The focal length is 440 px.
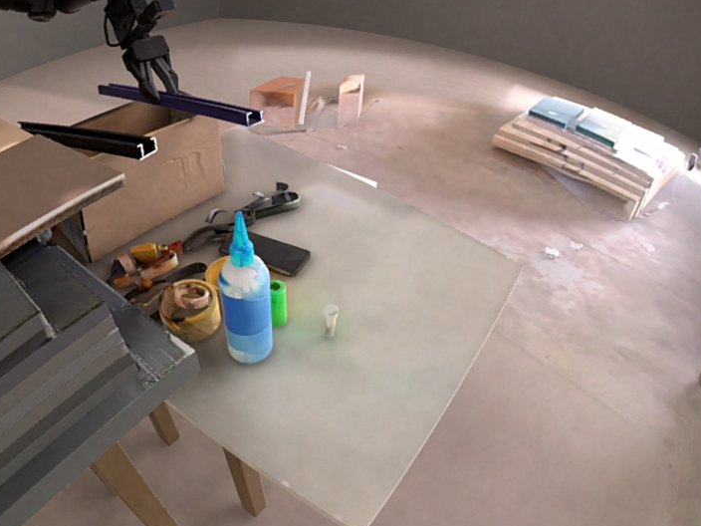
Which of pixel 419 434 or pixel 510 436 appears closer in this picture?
pixel 419 434

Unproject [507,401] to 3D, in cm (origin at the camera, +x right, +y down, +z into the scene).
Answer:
(54.6, 46.7, 139.9)

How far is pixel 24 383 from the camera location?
0.29 metres

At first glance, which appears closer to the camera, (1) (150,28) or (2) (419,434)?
(2) (419,434)

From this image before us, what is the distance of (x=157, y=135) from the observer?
2.326 feet

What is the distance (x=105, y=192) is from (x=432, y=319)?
0.48 metres

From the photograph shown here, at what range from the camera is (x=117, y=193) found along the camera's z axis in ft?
2.26

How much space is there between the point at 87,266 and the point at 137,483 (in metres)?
0.39

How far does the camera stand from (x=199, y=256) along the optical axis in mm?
730

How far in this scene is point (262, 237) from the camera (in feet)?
2.52

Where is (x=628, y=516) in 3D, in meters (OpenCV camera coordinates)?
(0.912, 0.777, 1.048)

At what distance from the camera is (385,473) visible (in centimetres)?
45.1

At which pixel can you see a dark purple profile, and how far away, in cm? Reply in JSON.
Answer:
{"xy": [205, 110], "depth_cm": 71.5}

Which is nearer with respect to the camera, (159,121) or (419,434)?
(419,434)

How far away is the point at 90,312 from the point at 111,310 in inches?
6.44

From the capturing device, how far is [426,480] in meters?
1.16

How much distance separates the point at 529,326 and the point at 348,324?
1.32 metres

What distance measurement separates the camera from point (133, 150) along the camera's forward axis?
1.997 ft

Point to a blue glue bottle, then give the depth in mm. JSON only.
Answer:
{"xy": [243, 315], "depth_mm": 500}
